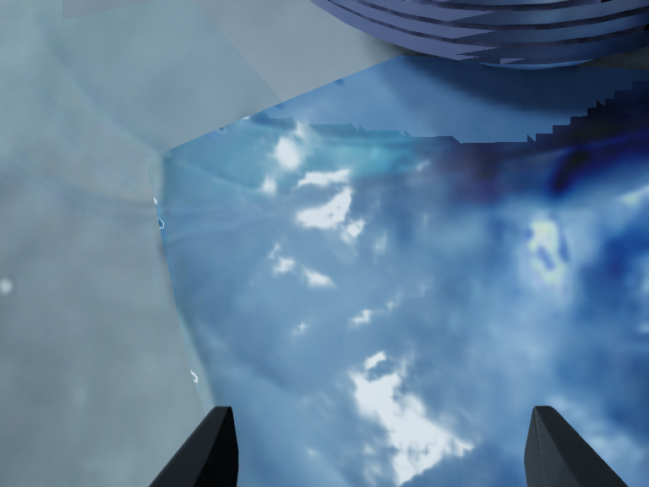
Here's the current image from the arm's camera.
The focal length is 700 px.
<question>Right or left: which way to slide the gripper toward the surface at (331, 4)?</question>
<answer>Relative to my fingers, the surface at (331, 4) is on my left.</answer>
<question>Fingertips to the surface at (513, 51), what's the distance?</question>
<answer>Straight-line range from the fingertips to the surface at (513, 51): 39.3 cm.</answer>
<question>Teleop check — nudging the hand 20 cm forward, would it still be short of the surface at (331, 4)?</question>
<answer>yes</answer>
